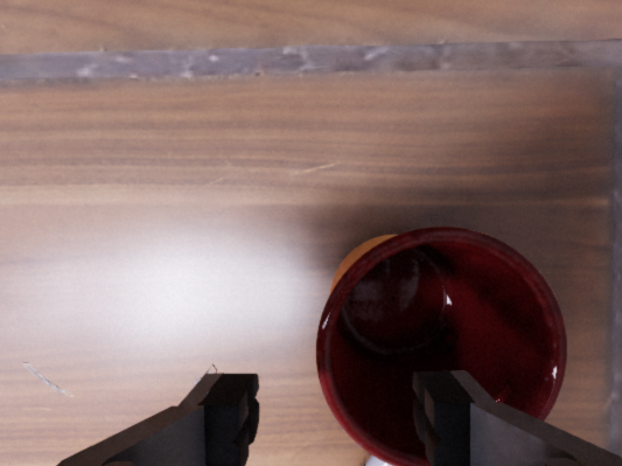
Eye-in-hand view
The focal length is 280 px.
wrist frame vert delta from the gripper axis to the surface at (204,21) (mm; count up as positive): +178
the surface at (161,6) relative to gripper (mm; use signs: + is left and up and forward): (+108, +188, +95)
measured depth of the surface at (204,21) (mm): 175
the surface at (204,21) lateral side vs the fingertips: left
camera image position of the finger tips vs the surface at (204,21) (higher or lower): lower
